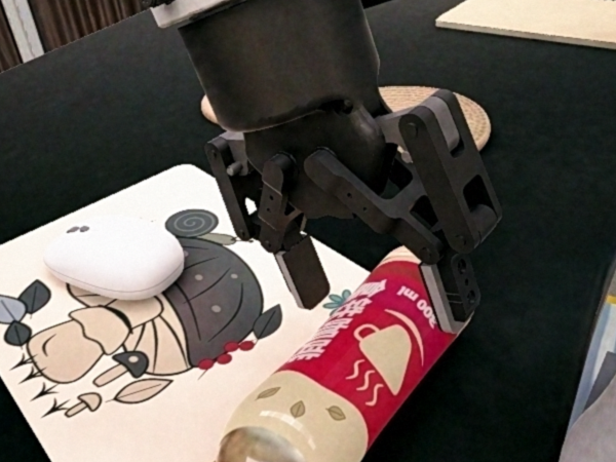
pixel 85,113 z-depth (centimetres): 64.3
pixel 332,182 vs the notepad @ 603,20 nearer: pixel 332,182
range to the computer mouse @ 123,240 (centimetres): 39.0
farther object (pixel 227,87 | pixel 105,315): pixel 105,315
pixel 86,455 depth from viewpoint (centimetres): 29.8
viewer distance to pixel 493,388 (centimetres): 31.6
